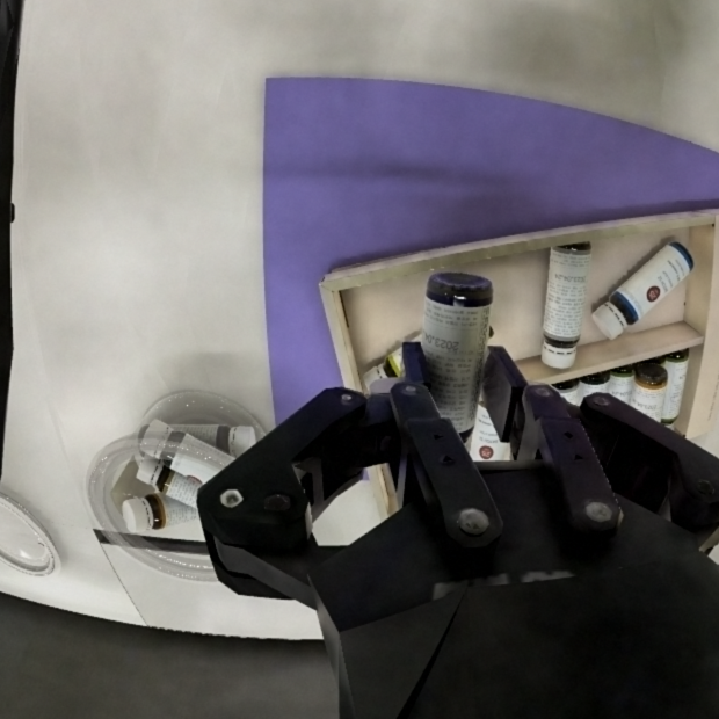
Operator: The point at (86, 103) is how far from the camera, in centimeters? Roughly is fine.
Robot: Approximately 19 cm.
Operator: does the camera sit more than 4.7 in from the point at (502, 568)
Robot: No
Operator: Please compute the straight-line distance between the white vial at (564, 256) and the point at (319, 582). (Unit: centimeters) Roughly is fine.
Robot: That's roughly 22 cm.
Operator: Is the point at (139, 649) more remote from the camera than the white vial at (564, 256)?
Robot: Yes
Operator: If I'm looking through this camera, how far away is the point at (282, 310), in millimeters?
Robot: Somewhere near 254 mm.
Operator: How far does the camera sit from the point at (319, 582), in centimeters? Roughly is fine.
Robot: 7 cm.
